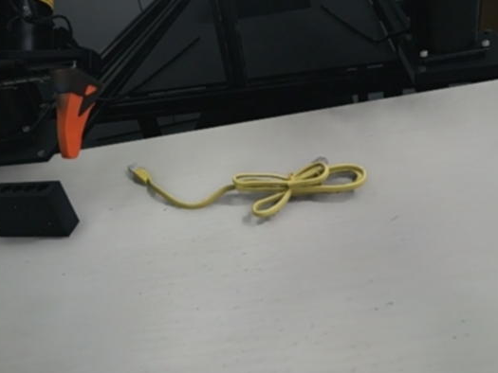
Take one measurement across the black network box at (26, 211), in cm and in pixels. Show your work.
Real span ≈ 5.8 cm
Edge pixels: (26, 181), (27, 237)
Span in the image = √((27 − 26)² + (237 − 181)²) = 56 px
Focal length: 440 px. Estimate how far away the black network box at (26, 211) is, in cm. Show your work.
Distance from the camera = focal length × real span ÷ span in the image = 440 × 5.8 ÷ 56 = 45.6 cm
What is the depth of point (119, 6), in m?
1.879
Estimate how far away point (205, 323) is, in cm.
31.4
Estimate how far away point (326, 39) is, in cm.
81.4
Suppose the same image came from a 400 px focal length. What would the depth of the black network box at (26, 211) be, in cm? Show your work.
Distance from the camera = focal length × real span ÷ span in the image = 400 × 5.8 ÷ 56 = 41.4 cm
